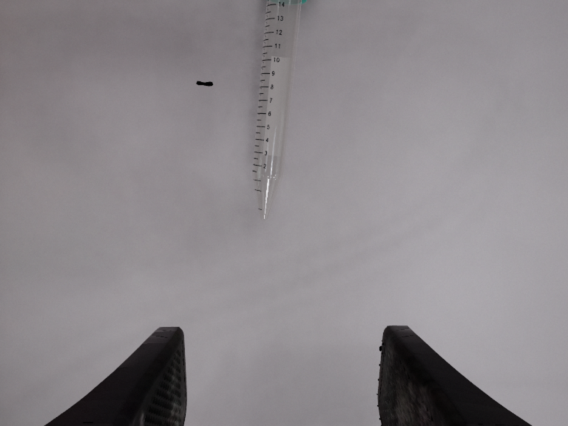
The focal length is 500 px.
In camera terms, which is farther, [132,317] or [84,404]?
[132,317]

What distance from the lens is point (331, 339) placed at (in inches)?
10.58

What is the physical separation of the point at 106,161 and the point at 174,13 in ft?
0.269

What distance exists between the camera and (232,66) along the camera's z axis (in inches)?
9.94

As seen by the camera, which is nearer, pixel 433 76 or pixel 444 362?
pixel 444 362

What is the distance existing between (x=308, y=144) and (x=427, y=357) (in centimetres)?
17.2

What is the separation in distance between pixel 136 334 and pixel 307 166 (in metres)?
0.128

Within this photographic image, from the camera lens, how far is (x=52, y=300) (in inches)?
10.46

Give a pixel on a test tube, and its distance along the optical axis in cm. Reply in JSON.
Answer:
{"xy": [271, 143], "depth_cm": 24.0}

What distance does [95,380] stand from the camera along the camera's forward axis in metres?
0.271

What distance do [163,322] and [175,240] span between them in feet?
0.147

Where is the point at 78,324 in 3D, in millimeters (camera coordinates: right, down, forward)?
(-110, 60, 267)

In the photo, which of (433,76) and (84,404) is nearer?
(84,404)

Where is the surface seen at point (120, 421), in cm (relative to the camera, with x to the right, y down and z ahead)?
(-2.5, 3.2, 7.6)

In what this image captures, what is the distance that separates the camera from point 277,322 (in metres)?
0.267

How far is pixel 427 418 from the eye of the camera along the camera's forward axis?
88 millimetres

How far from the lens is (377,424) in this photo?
0.274 meters

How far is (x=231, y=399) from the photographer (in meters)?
0.272
